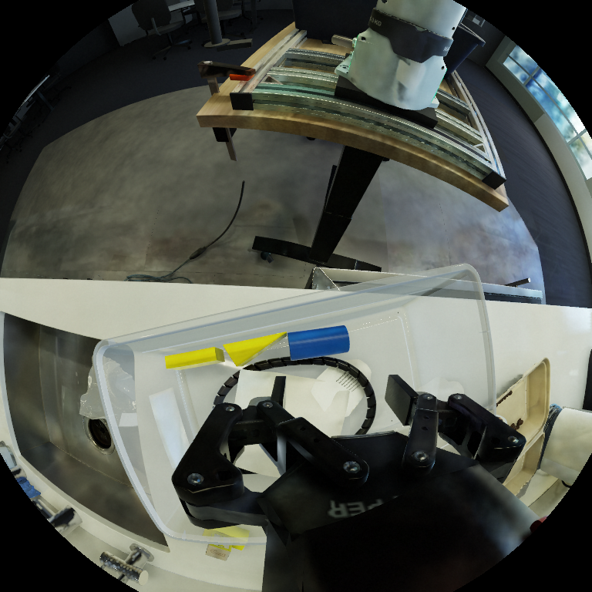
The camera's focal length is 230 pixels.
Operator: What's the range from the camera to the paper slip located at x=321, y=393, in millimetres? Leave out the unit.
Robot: 236
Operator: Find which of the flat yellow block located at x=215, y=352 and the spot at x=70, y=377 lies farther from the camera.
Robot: spot at x=70, y=377
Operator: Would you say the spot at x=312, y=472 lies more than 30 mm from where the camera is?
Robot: yes
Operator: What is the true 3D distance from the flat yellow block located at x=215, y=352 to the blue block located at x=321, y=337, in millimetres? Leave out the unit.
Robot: 105
